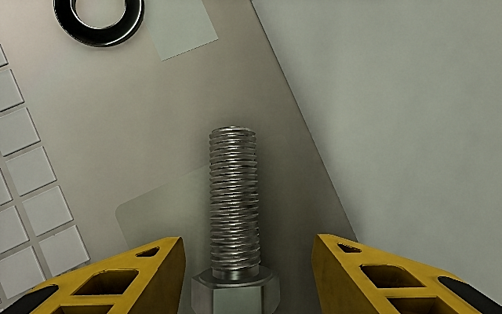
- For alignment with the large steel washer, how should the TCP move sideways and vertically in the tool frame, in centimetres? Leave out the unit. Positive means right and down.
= [-7.2, -6.9]
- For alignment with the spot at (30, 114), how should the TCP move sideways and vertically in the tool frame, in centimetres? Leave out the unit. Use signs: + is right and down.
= [-9.0, -3.6]
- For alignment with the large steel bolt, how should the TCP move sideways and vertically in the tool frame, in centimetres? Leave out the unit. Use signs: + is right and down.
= [-0.6, -0.8]
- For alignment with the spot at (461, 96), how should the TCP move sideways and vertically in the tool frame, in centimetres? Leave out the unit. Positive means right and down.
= [11.4, -3.4]
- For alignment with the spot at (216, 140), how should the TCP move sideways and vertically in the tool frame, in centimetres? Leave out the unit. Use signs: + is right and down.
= [-1.2, -2.9]
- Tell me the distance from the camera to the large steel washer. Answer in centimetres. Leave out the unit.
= 10.9
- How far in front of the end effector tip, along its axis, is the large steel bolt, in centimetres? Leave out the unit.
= 0.8
